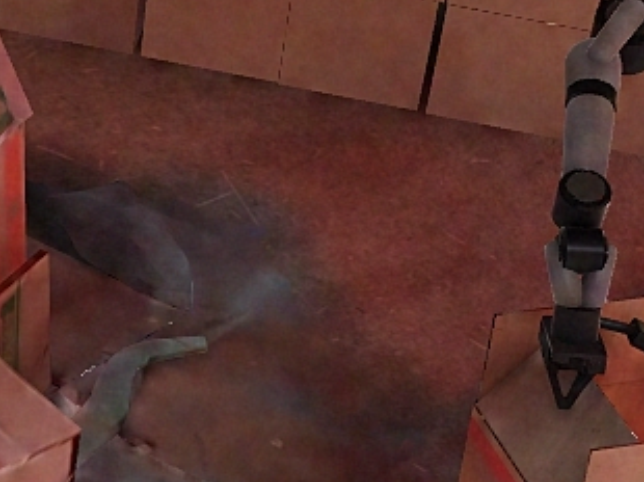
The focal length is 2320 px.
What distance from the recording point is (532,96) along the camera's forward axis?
4.288 meters

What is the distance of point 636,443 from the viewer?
2.701 meters

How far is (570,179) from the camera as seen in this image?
2795 millimetres

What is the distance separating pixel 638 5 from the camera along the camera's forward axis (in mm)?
2937

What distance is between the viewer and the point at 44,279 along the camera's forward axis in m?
3.426

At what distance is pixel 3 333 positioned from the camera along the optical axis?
335.8cm
